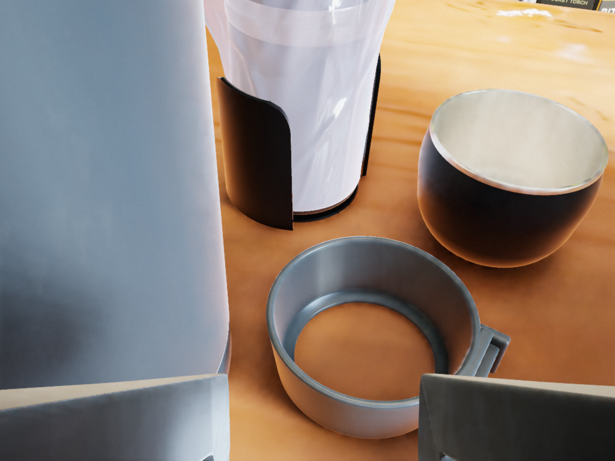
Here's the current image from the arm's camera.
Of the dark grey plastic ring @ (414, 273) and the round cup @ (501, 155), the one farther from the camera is the round cup.
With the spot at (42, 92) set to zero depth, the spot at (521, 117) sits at 0.19 m.
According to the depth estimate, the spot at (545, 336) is 0.24 m from the camera.
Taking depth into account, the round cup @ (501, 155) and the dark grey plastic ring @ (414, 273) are 0.09 m apart.
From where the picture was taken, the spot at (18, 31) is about 0.09 m away.
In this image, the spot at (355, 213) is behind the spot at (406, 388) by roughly 0.07 m.
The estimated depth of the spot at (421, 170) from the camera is 0.26 m.
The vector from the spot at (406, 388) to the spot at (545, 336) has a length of 0.07 m.
